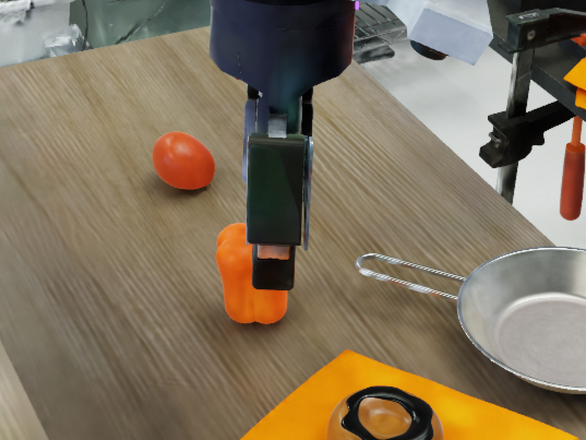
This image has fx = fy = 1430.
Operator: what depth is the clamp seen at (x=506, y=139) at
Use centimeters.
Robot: 118
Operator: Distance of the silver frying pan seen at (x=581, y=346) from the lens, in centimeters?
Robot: 87
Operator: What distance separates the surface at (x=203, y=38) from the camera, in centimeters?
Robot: 119
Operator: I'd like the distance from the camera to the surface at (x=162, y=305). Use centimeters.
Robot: 90
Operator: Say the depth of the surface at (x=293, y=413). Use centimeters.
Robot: 79
